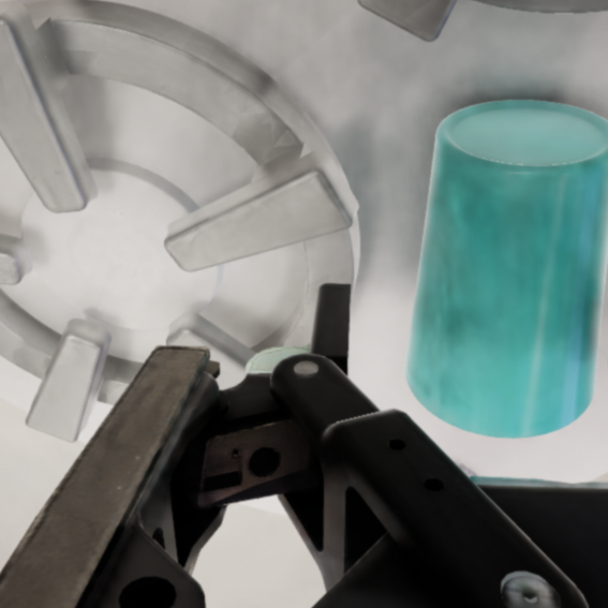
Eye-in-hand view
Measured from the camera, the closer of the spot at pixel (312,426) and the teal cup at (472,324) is the spot at pixel (312,426).
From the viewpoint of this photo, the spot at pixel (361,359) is 22.9 cm away.
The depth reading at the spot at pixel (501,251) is 14.7 cm.
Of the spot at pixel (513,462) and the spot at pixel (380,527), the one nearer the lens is the spot at pixel (380,527).
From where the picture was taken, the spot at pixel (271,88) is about 16.9 cm away.
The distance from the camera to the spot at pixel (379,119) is 17.5 cm.
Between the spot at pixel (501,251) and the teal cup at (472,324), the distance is 2.0 cm.
